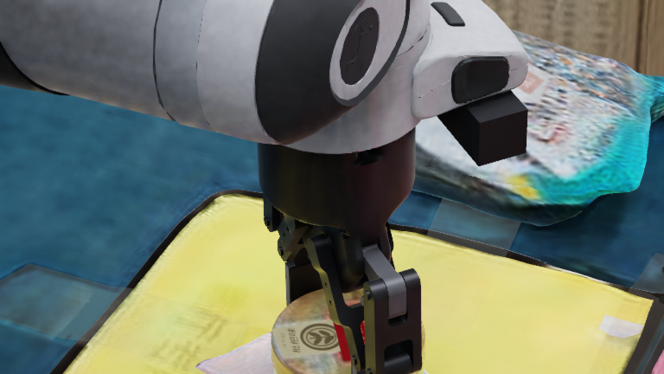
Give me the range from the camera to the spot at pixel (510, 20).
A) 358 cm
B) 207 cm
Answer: B
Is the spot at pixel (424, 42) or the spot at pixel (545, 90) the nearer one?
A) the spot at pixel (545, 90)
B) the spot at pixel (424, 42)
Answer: B
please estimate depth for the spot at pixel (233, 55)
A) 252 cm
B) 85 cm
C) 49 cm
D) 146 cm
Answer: B
